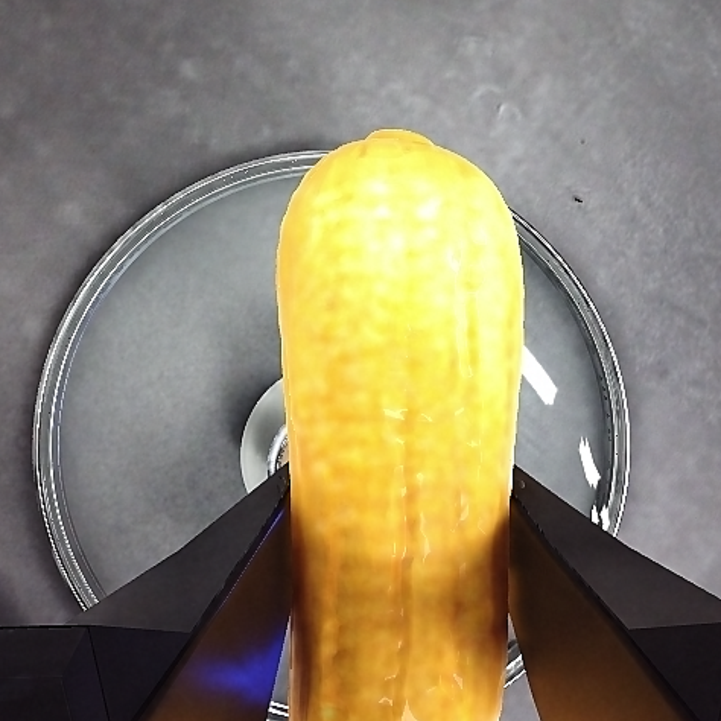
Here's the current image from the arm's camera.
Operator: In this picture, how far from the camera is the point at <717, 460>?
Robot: 29.5 cm
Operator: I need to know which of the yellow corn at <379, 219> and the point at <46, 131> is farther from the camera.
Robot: The point at <46, 131>
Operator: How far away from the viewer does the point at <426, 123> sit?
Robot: 28.7 cm
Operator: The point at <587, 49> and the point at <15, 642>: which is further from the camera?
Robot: The point at <587, 49>
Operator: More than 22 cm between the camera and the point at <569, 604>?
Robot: Nope
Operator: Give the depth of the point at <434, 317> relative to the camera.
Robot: 10.1 cm
